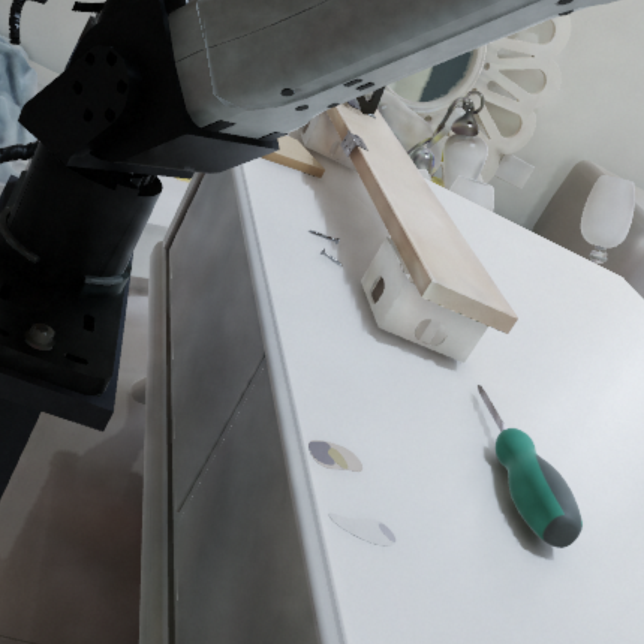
How far into the scene is the long light wooden plank at (381,163), counting from the camera?
A) 896 millimetres B) 1307 millimetres C) 614 millimetres

A

Assess if the green screwdriver at (536,506) is at a larger distance from the camera than the spot at pixel (23,391).
A) Yes B) No

A

How far back from the lens is the spot at pixel (373,174)?
A) 1585 millimetres B) 451 millimetres C) 846 millimetres

C

what is distance of the spot at pixel (86,572) to the camera
A) 3095 millimetres B) 532 millimetres C) 1720 millimetres D) 956 millimetres

D

Which of the two, the spot at pixel (321,637) or the spot at pixel (69,474), is further from the camera?
A) the spot at pixel (321,637) B) the spot at pixel (69,474)

B

Q: distance between the long light wooden plank at (381,163) and the green screwdriver at (536,506)?
A) 822 millimetres B) 455 millimetres

B

What depth does the camera see the spot at pixel (216,104) at?
A) 382 millimetres B) 840 millimetres

A

What's the range from the camera to the spot at pixel (12,604)?
A) 877 millimetres B) 1438 millimetres C) 2358 millimetres D) 3865 millimetres

A

